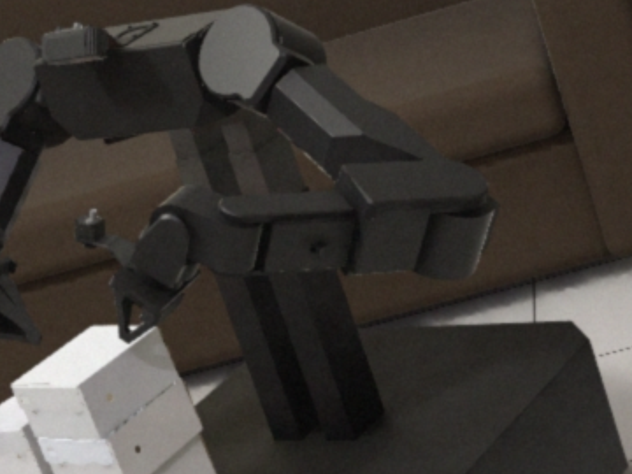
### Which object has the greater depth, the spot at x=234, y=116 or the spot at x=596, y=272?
The spot at x=596, y=272.

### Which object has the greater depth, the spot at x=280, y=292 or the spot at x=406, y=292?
The spot at x=406, y=292.

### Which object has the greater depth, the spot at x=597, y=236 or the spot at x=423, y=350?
The spot at x=597, y=236.

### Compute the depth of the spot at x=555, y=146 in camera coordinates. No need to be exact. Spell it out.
Three hundred seventy-three centimetres.

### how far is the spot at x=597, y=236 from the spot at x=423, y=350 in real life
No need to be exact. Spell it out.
Seventy-two centimetres.

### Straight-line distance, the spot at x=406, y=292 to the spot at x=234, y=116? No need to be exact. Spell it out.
One hundred fourteen centimetres.

